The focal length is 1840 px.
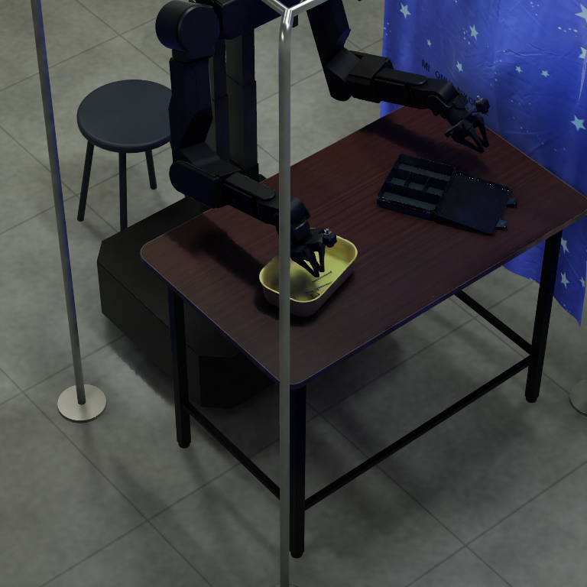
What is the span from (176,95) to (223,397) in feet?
3.303

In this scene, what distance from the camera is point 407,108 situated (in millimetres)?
4999

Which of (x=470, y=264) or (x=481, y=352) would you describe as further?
(x=481, y=352)

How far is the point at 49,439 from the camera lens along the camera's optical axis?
5128mm

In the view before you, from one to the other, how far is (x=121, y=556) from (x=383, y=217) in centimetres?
112.4

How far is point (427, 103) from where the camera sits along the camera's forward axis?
184.92 inches

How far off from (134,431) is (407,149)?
1.103 metres

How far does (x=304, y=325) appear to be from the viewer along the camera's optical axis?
14.472 feet

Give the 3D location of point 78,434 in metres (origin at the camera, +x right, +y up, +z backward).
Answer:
(-0.600, -0.393, -5.142)

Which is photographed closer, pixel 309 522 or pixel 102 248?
pixel 309 522

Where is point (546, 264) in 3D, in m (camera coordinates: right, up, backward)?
(0.665, 0.078, -4.859)

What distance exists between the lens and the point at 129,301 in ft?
17.170

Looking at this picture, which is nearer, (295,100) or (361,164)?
(361,164)

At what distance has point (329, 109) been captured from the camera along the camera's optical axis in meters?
6.168

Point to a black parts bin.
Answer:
[419, 184]

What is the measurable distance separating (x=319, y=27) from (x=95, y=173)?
1419 millimetres

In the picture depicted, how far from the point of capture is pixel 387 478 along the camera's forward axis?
503.4cm

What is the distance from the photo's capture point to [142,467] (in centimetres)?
505.8
